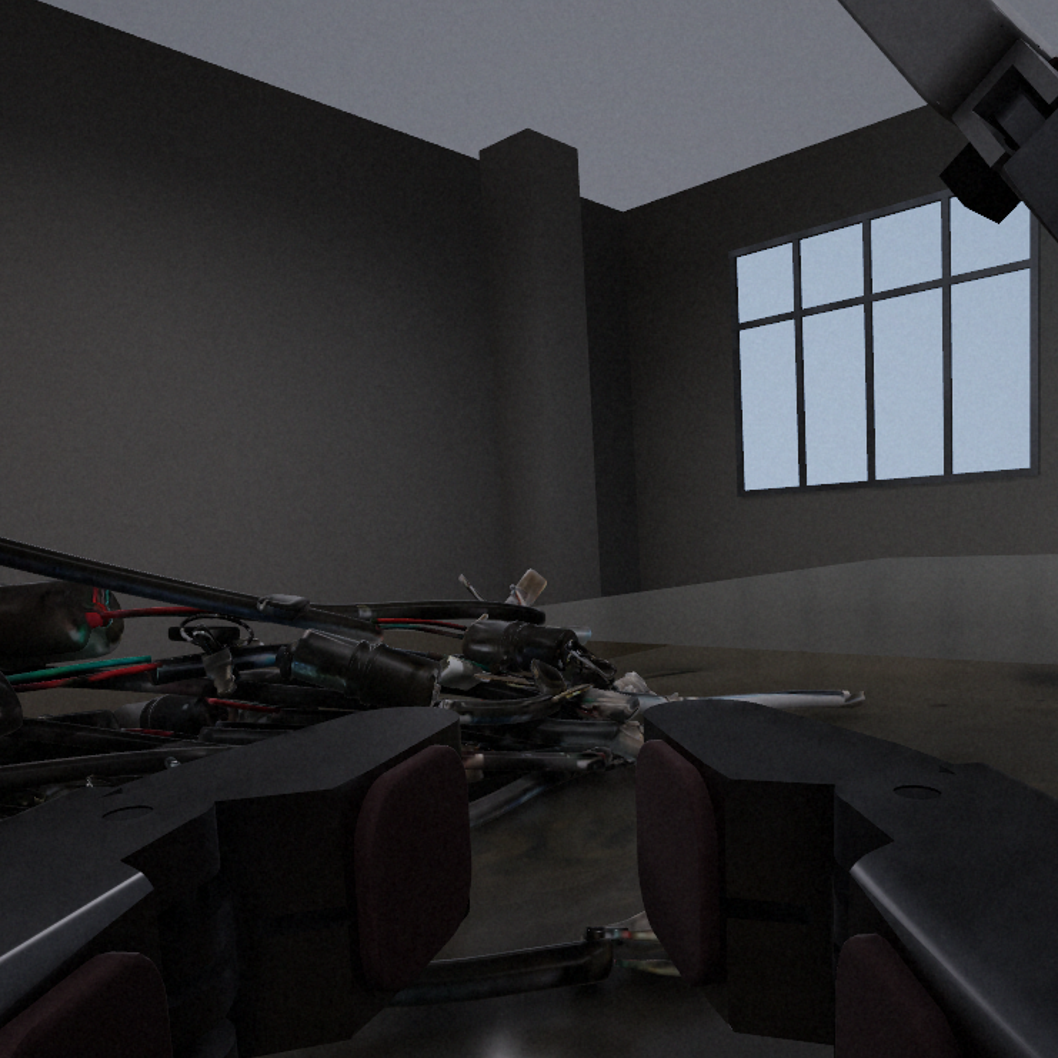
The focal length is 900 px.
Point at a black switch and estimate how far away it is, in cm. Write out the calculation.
Location: (404, 671)
Edges: (287, 646), (439, 694)
Apparent size = sqrt((439 - 287)^2 + (694 - 646)^2) = 159 px
Actual size ≈ 5.9 cm
Distance = focal length * actual size / apparent size = 900 * 5.9 / 159 = 33.4 cm
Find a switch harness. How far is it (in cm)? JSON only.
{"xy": [32, 771], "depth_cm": 28.0}
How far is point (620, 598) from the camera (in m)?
1.428
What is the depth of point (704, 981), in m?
0.116
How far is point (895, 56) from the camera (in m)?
0.387
